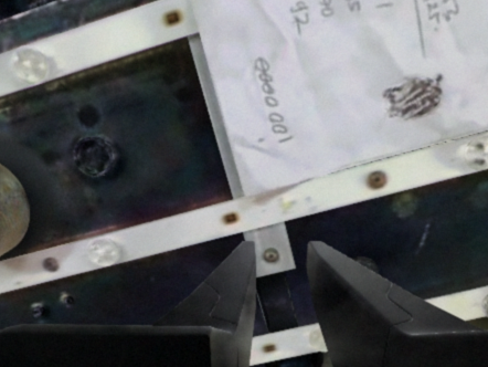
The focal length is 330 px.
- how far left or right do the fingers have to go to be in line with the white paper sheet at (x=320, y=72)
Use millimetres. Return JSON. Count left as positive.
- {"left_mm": -19}
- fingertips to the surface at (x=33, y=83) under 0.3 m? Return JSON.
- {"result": true}
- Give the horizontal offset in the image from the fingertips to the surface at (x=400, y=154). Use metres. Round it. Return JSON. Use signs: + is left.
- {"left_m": -0.06}
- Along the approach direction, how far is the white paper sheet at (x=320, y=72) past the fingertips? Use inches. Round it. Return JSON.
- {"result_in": 2}
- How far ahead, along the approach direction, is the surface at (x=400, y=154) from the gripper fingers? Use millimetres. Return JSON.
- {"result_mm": 55}
